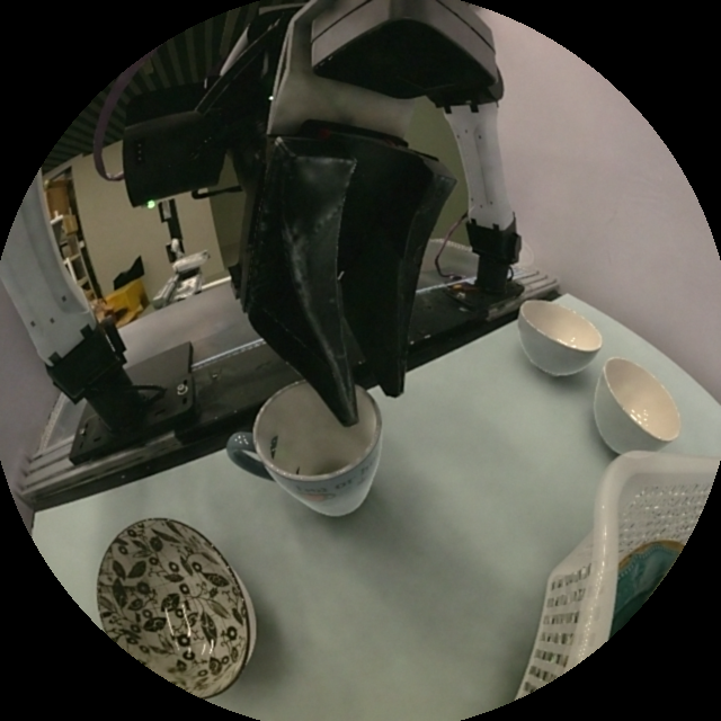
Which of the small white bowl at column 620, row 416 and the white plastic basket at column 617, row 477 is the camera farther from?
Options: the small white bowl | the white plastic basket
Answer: the small white bowl
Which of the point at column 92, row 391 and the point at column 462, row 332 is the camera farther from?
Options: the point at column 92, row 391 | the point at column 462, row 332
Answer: the point at column 462, row 332
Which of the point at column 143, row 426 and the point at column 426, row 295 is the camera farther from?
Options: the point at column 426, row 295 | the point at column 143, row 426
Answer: the point at column 426, row 295
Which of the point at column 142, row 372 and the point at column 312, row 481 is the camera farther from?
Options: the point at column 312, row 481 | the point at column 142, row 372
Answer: the point at column 142, row 372
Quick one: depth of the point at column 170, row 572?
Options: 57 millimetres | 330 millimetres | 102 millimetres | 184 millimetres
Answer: 102 millimetres
